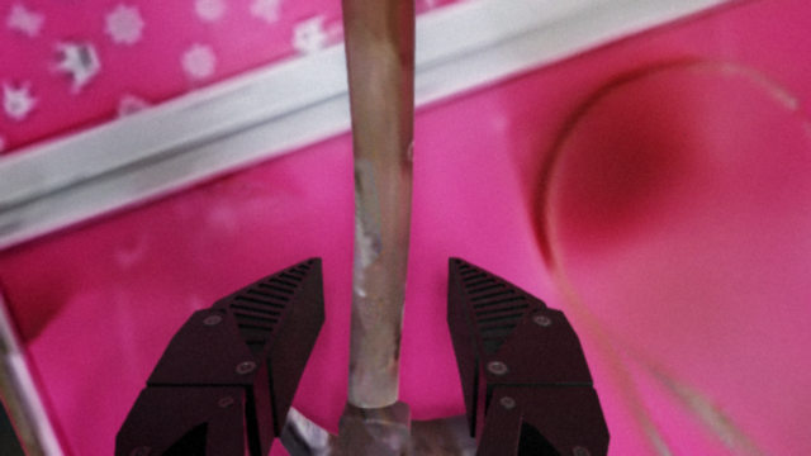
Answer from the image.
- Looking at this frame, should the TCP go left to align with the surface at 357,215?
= yes
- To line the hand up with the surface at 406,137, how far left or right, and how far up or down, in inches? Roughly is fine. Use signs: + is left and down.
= 0, -2
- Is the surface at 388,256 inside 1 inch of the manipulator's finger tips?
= yes
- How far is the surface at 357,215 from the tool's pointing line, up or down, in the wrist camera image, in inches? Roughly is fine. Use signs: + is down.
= -1
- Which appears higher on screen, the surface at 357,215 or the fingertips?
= the surface at 357,215
